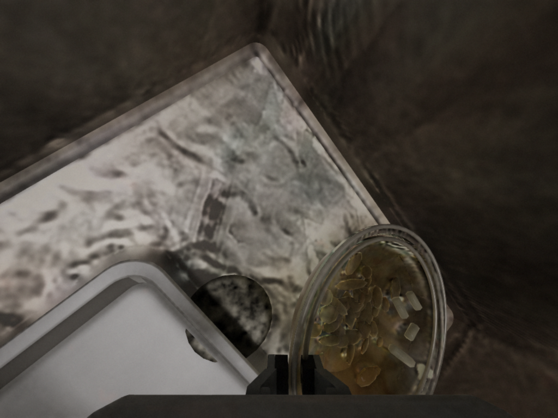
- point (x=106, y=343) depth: 18.4cm
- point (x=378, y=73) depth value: 15.5cm
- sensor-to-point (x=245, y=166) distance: 22.5cm
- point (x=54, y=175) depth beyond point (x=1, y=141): 4.2cm
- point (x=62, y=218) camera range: 18.1cm
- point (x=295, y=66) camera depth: 21.4cm
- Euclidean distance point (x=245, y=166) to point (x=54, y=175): 16.9cm
